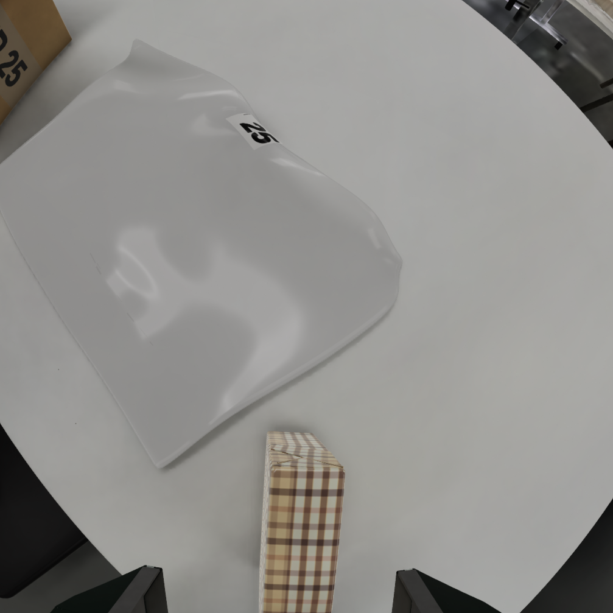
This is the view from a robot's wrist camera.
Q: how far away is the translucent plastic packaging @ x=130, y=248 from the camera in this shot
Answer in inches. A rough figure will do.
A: roughly 10 in
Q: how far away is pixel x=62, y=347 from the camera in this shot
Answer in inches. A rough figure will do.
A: roughly 9 in
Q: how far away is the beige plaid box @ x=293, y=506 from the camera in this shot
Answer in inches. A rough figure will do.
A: roughly 6 in
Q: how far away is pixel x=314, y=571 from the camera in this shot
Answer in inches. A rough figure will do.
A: roughly 6 in
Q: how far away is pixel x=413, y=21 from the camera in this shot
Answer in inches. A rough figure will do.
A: roughly 13 in
